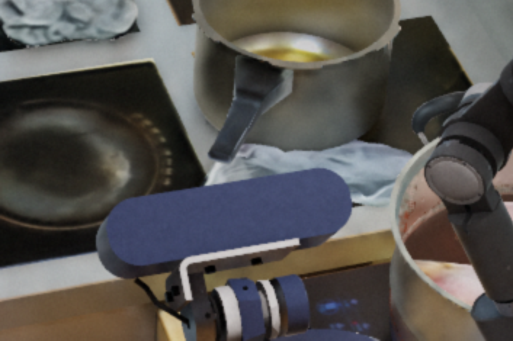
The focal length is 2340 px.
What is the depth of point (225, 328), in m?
1.423
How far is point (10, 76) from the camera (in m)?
2.669
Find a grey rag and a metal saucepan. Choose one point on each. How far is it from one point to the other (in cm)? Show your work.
Grey rag: pixel (92, 10), depth: about 274.9 cm
Metal saucepan: pixel (300, 38), depth: about 275.2 cm
Difference in the image plane: about 24.6 cm
Depth difference = 275.2 - 274.9 = 0.3 cm
Straight-line distance = sqrt(difference in the image plane^2 + depth difference^2) = sqrt(24.6^2 + 0.3^2) = 24.6 cm
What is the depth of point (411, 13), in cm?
282.9
